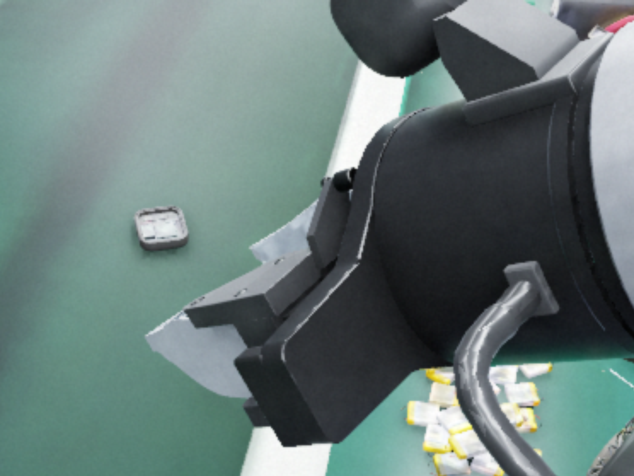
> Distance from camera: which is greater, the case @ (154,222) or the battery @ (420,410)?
I think the case.
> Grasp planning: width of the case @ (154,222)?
Around 37 millimeters across.
